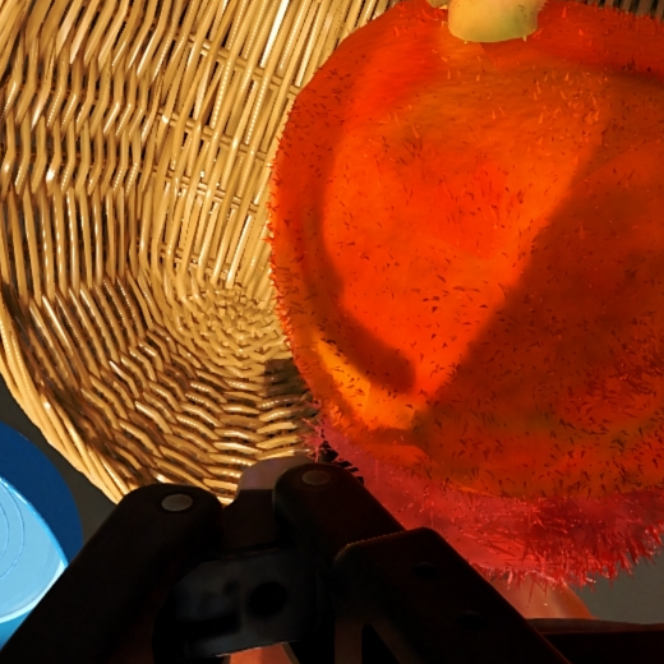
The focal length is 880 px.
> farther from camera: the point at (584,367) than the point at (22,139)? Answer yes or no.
no
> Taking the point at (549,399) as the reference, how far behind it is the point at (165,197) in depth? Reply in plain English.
Around 16.3 cm deeper.
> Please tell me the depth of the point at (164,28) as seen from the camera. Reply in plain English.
24.3 cm, roughly.
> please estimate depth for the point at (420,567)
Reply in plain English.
It's roughly 9.3 cm from the lens.
